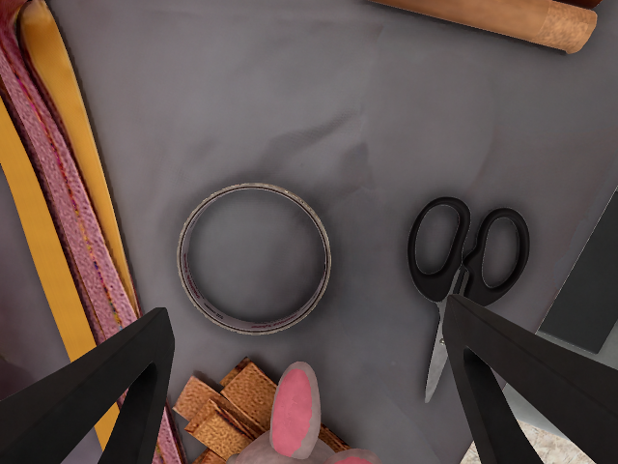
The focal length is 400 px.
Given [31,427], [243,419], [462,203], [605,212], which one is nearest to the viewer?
[31,427]

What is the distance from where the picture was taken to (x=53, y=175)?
0.209 meters

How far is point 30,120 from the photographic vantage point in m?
0.205

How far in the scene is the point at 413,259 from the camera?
0.211 metres

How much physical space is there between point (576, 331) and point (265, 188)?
1.671 ft

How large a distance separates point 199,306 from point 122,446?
0.410 feet

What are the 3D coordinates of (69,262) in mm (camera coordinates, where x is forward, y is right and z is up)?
(219, -131, -17)

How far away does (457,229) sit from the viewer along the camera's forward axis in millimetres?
212

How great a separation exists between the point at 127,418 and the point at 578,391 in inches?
3.63

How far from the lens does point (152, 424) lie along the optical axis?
0.097m

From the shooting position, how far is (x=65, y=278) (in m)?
0.217

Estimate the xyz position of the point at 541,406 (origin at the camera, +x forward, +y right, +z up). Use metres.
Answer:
(0.071, 0.041, -0.031)

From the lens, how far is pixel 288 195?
204 mm

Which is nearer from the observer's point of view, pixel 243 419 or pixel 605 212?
pixel 243 419

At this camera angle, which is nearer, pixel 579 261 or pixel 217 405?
pixel 217 405

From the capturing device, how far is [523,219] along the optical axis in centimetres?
20.7

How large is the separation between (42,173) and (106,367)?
0.179 metres
